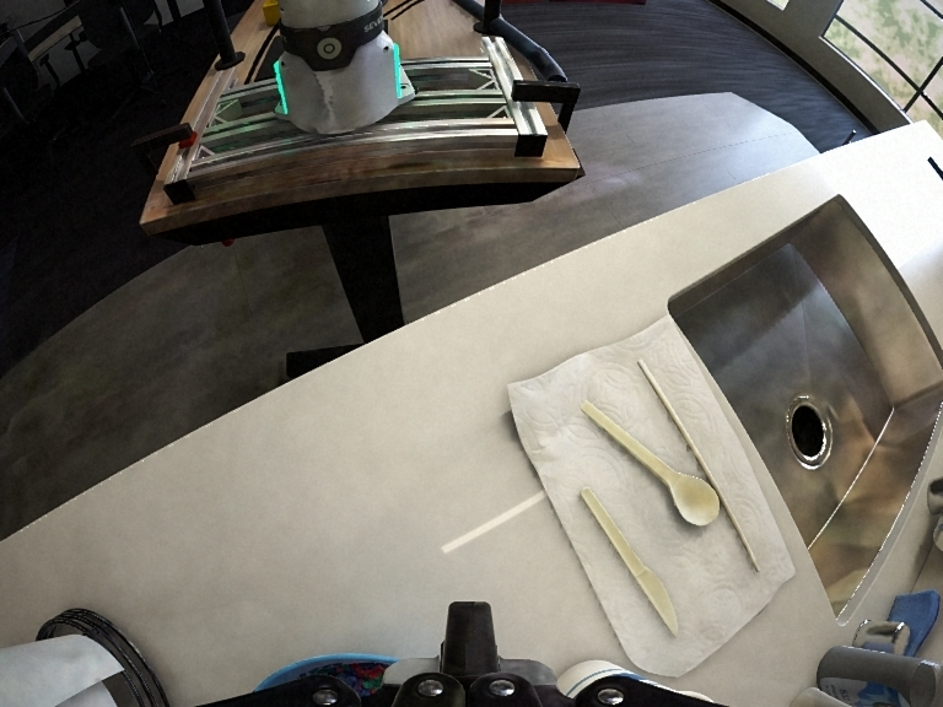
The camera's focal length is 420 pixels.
Operator: Measured only along the gripper's pointing direction, how far away from the fingertips is the surface at x=184, y=669?
Robot: 12.5 cm
Operator: Measured only along the gripper's pointing direction, how far away from the fingertips is the wire stand seen at x=75, y=613?
Robot: 11.5 cm
Operator: Measured only along the gripper's pointing direction, how far away from the fingertips is the beige spoon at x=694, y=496?
Robot: 19.3 cm
